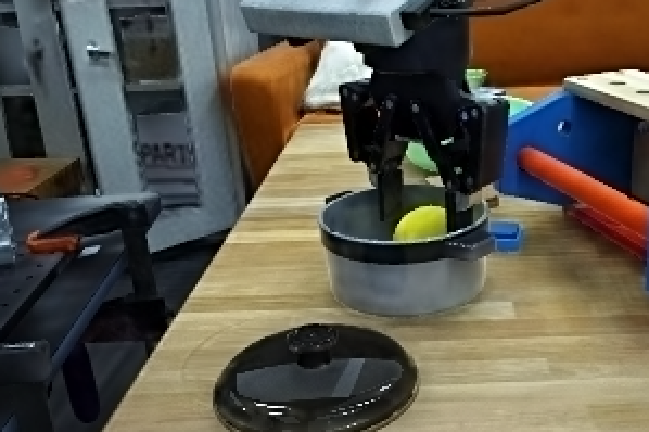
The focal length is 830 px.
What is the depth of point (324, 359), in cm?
48.7
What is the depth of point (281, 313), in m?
0.595
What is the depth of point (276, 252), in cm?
70.2
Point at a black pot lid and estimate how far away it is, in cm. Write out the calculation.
Position in the image: (320, 363)
Opposite edges: (214, 386), (421, 386)
Size in pixels = 421 − 214 = 207 px
True size ≈ 12.1 cm
Distance from the camera = focal length × true size ÷ size in pixels = 830 × 12.1 ÷ 207 = 48.5 cm
